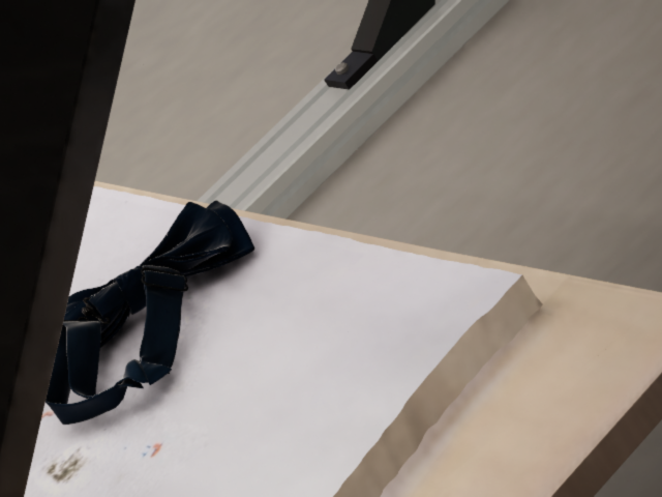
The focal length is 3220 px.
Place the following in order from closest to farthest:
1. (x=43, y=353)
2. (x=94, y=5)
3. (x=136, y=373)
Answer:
1. (x=94, y=5)
2. (x=43, y=353)
3. (x=136, y=373)

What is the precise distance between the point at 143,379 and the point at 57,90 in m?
0.494

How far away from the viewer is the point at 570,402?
4.483 ft

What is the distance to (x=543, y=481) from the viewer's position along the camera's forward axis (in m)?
1.331

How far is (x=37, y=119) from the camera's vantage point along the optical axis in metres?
1.017

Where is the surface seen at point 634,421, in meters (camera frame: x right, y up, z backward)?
(0.127, -0.072, -1.343)

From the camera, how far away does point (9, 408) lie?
1071 mm

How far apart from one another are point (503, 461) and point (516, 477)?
0.054 ft

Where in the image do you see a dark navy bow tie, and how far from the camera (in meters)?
[145,287], 1.544 meters

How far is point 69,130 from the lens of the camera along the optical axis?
3.364 ft

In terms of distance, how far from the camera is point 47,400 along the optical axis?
1.521 m

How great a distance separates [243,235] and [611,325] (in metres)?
0.243

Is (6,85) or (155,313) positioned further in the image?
(155,313)

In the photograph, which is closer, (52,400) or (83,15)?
(83,15)

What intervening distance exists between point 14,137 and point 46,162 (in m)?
0.014

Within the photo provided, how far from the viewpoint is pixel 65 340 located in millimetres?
1553

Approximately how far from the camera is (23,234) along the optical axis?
103.7 cm

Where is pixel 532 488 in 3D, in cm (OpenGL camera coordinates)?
(8.3, -9.9, -133.2)
